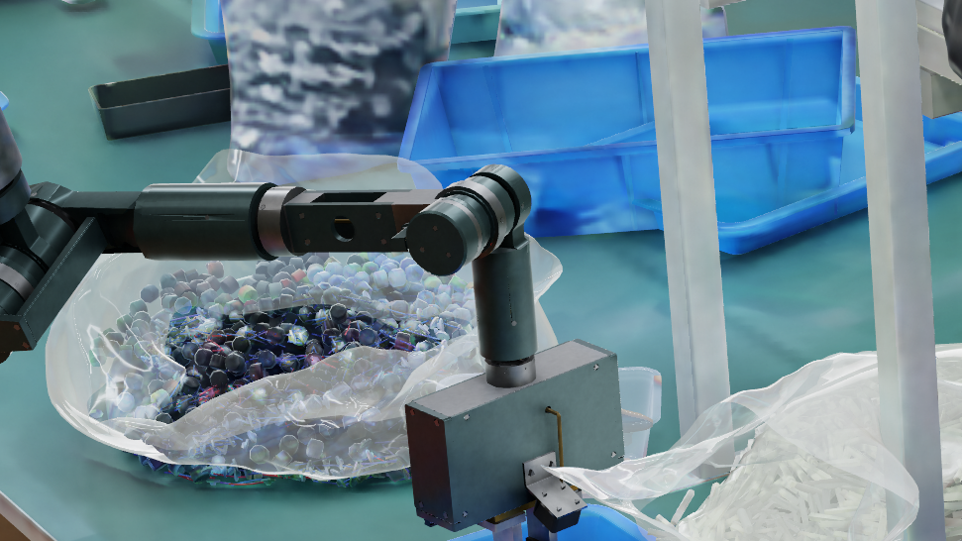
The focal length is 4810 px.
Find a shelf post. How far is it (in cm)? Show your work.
Position in the image: (702, 351)
Edge pixels: (660, 194), (714, 190)
Size in pixels = sqrt((714 - 660)**2 + (194 - 190)**2) = 54 px
Actual size ~ 3.9 cm
Depth = focal length * actual size / size in pixels = 4810 * 3.9 / 54 = 347.4 cm
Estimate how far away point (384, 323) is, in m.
3.670
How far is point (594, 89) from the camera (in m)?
4.180
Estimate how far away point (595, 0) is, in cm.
439.1
